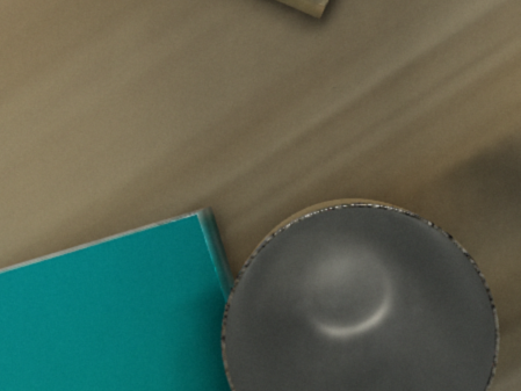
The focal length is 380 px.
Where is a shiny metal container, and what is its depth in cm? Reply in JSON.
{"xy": [352, 326], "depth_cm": 16.4}
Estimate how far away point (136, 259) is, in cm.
14.6
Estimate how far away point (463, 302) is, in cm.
12.9
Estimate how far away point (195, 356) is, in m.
0.150
